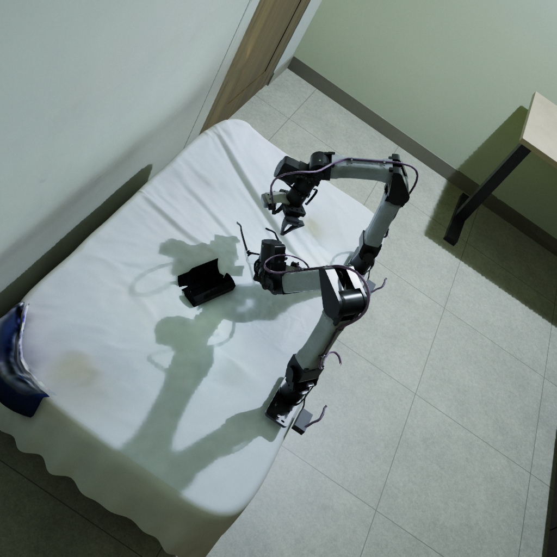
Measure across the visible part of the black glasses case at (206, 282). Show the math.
Real size ≈ 10.9 cm
Opposite edges: (198, 265), (213, 298)
Size in pixels = √((213 - 198)² + (298 - 265)²) = 36 px
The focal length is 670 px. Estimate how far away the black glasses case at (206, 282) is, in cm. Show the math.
Distance from the camera = focal length × real size / size in pixels = 670 × 10.9 / 36 = 202.9 cm
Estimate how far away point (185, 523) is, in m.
1.63
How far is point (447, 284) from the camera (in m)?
3.40
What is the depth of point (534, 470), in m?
2.87
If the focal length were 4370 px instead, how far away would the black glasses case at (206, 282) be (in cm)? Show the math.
Distance from the camera = focal length × real size / size in pixels = 4370 × 10.9 / 36 = 1323.1 cm
